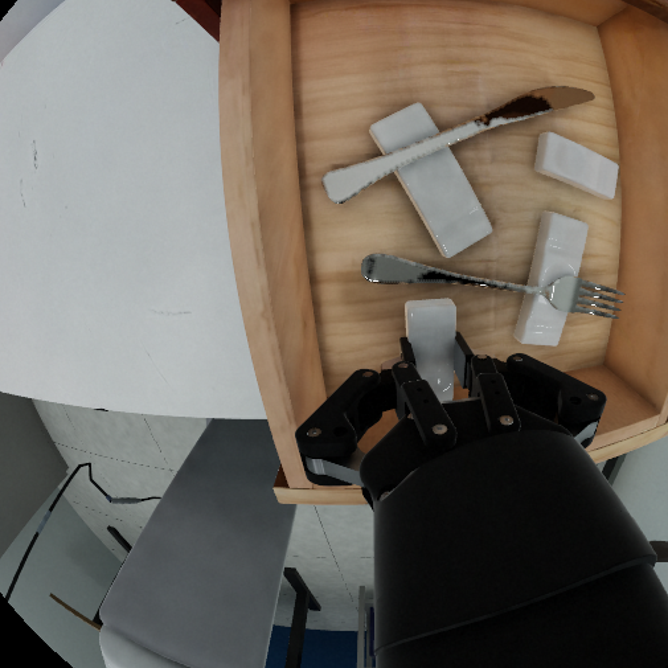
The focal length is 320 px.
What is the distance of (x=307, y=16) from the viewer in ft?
0.482

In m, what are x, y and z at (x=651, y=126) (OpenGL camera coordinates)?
(0.217, 0.140, -0.106)

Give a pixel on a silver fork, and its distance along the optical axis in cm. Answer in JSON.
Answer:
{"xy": [413, 273], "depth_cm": 20.7}

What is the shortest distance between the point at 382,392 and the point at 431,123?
0.529ft

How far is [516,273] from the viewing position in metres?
0.202

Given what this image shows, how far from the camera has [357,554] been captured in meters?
1.258

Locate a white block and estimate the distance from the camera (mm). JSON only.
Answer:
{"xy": [429, 179], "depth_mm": 175}

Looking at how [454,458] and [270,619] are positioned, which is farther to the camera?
[270,619]

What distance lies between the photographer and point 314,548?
49.72 inches

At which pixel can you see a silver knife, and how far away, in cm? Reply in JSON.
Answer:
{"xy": [541, 103], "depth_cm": 14.6}

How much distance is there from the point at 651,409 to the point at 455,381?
0.542 ft

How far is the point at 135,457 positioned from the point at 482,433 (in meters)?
1.506

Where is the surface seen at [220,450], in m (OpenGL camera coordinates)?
(-0.197, -0.201, -0.508)

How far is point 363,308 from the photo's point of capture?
0.226 m

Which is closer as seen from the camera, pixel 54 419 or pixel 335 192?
pixel 335 192

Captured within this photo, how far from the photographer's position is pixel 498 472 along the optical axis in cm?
6.1

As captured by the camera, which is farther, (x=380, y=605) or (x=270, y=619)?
(x=270, y=619)

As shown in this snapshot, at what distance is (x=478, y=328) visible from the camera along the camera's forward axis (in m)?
0.222

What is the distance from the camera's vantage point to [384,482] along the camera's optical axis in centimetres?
9.6

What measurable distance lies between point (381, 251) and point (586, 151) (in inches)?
6.67
